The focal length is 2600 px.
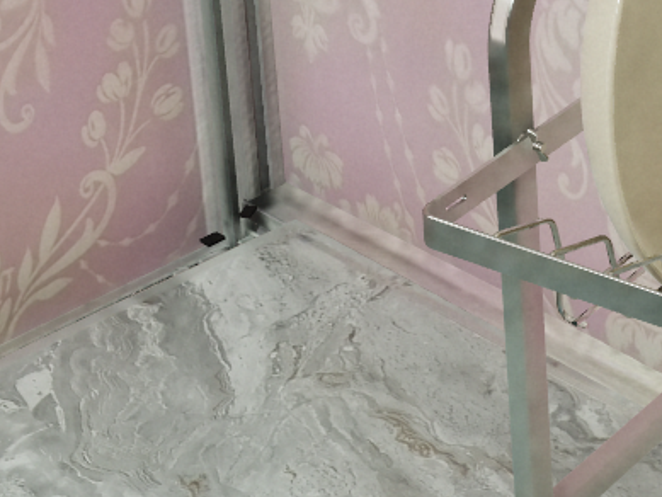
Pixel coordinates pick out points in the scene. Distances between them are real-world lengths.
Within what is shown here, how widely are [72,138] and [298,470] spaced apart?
11.51 inches

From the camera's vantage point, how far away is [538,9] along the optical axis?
1364mm

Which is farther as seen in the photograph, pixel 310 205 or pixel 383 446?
pixel 310 205

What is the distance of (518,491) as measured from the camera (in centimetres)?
103.5

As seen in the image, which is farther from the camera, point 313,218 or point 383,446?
point 313,218

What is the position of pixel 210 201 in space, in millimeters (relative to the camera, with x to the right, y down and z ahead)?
(-75, -29, 1620)

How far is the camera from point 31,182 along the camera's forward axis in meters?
1.52

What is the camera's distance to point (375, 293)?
1.49m

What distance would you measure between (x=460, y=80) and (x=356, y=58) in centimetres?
8.8

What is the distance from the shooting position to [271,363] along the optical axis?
1.43 metres

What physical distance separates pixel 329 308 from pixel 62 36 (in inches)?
8.60

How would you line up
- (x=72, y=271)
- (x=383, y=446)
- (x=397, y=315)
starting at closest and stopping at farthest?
(x=383, y=446), (x=397, y=315), (x=72, y=271)

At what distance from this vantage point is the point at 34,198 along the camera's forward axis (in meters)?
1.53

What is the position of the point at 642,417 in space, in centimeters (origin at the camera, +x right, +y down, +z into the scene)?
(13.2, 7.2, 109.6)

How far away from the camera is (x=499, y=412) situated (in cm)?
137.4

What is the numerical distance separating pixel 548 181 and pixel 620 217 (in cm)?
53.5

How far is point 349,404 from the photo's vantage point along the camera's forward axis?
138.9 centimetres
